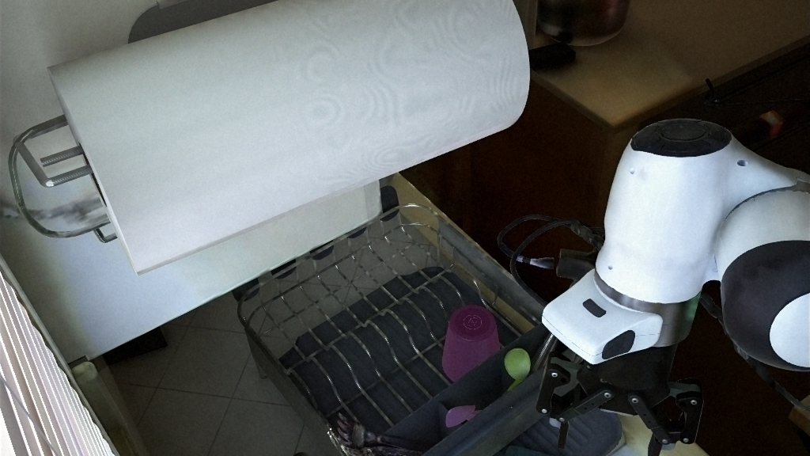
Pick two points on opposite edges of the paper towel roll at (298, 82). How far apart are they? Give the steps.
True size: about 12.6 cm
Edge pixels: (267, 4), (343, 193)
Size in the image = sqrt((343 - 267)^2 + (193 - 4)^2) = 204 px
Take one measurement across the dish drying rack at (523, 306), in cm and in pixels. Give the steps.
True size: about 33.4 cm
Edge pixels: (274, 384), (474, 245)
Size in the image = sqrt((474 - 274)^2 + (384 - 245)^2) = 244 px
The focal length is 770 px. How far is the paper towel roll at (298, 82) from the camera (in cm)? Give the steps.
Distance = focal length * true size / size in the image = 770 * 12.6 / 204 = 47.6 cm
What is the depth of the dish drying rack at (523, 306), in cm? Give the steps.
Distance = focal length * true size / size in the image = 770 * 33.4 / 244 = 105.4 cm
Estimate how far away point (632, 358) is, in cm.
65.1
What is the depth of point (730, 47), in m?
1.56
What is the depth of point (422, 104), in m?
0.48
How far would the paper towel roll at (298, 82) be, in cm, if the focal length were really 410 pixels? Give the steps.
Distance = focal length * true size / size in the image = 410 * 12.6 / 204 = 25.3 cm
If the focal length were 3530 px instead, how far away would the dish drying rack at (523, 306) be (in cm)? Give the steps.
Distance = focal length * true size / size in the image = 3530 * 33.4 / 244 = 483.2 cm
